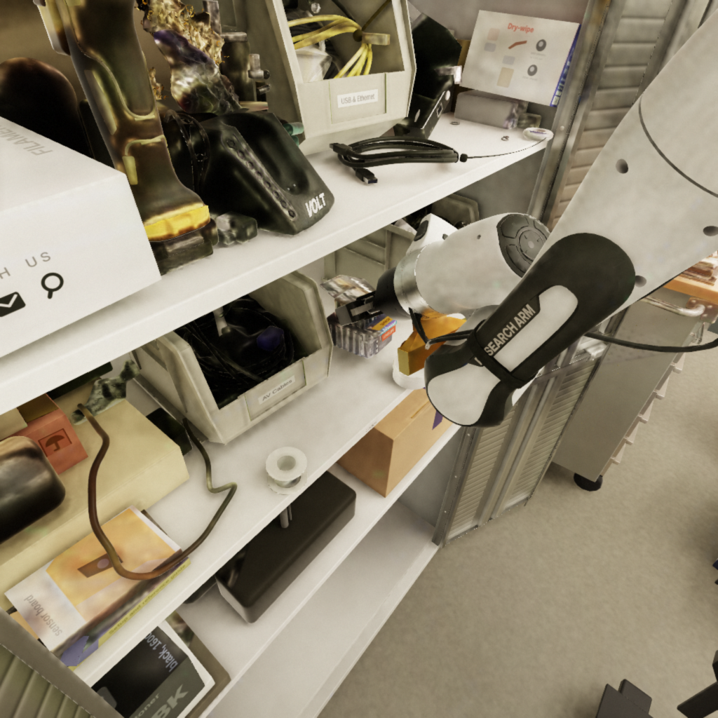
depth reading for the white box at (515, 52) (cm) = 67.1
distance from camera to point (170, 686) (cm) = 54.9
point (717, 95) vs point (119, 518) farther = point (119, 518)
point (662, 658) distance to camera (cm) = 131.8
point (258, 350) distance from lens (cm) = 63.7
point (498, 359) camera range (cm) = 38.9
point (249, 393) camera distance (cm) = 57.3
